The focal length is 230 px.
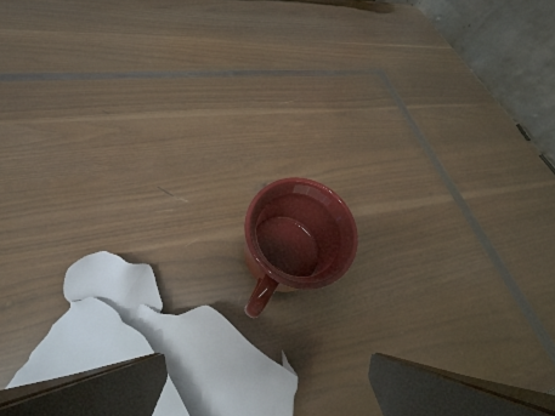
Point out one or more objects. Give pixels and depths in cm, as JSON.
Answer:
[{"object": "red cup", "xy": [300, 243], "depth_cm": 26.1}]

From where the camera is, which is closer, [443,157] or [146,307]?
[146,307]

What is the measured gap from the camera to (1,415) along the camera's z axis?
0.111ft

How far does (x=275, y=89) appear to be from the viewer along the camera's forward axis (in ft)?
1.182

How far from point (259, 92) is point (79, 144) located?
24.4 cm

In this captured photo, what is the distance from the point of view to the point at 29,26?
1.041ft

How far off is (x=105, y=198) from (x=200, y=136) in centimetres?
13.0

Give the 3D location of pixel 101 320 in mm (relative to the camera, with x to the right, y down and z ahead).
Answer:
(-134, 85, 175)

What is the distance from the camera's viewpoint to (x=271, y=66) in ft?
1.252

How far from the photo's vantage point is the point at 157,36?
0.358 metres

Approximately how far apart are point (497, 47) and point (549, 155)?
22.6cm

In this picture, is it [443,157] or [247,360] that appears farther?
[443,157]

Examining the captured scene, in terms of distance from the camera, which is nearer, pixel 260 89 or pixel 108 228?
pixel 108 228

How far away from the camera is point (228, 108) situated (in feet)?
1.069

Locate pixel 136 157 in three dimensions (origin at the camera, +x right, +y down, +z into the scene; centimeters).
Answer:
(-16.8, -6.1, 26.8)

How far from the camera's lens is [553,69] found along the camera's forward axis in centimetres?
39.0

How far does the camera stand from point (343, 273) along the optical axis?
17.7 cm

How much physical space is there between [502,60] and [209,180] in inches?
23.16
